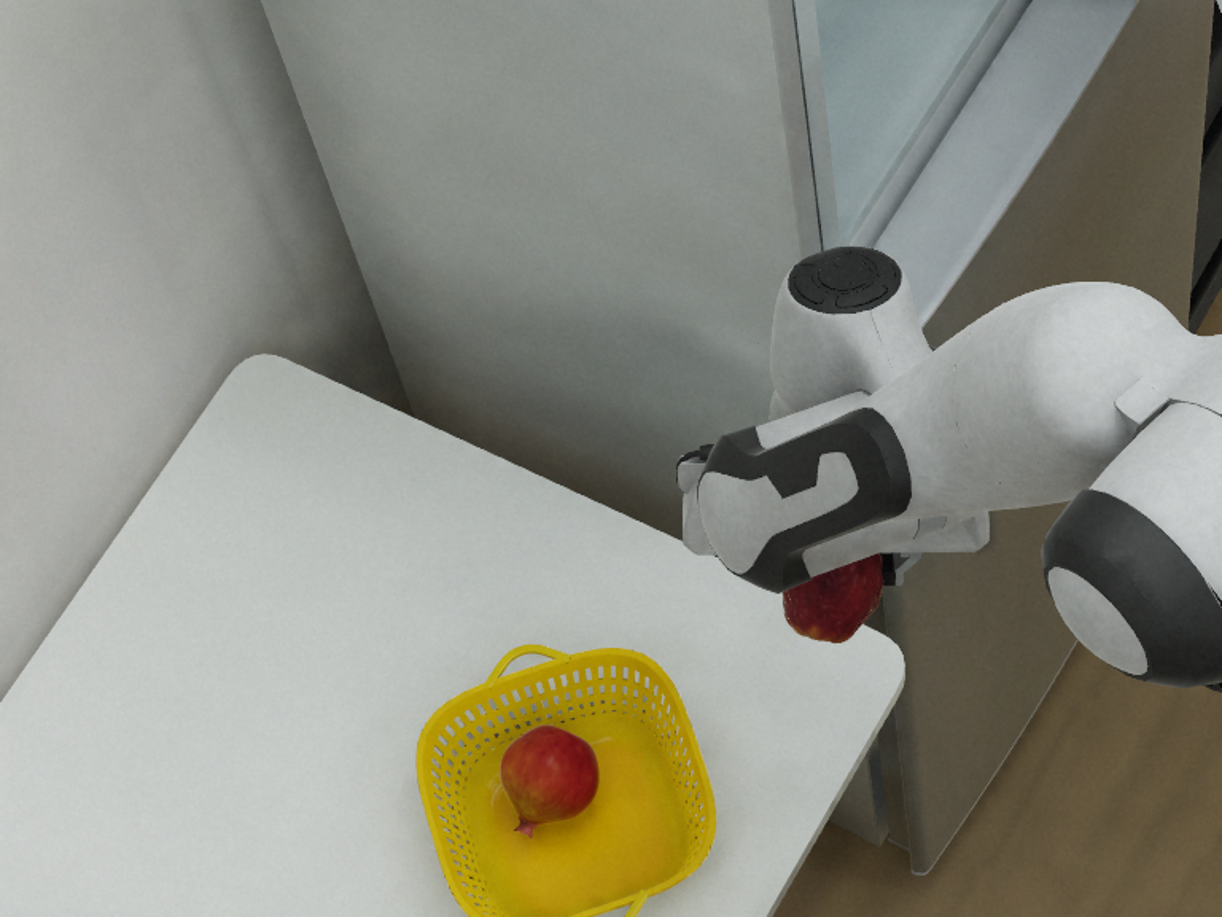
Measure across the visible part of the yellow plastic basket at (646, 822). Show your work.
Real span ≈ 21.1 cm
Edges: (416, 780), (709, 780)
Apparent span = 709 − 416 = 293 px
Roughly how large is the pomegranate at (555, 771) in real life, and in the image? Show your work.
Real span ≈ 7.1 cm
Edges: (506, 795), (594, 753)
Apparent span = √((594 − 506)² + (795 − 753)²) = 98 px
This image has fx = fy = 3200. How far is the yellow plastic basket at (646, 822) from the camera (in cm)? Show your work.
Depth = focal length × real span ÷ apparent span = 3200 × 21.1 ÷ 293 = 230.4 cm
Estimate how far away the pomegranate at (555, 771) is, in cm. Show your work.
Depth = focal length × real span ÷ apparent span = 3200 × 7.1 ÷ 98 = 231.8 cm
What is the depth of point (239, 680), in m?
2.44
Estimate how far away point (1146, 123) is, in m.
2.47
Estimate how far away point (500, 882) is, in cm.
232.7
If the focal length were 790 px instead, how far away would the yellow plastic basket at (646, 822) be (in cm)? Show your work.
Depth = focal length × real span ÷ apparent span = 790 × 21.1 ÷ 293 = 56.9 cm
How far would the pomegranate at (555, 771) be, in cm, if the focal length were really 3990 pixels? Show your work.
Depth = focal length × real span ÷ apparent span = 3990 × 7.1 ÷ 98 = 289.1 cm
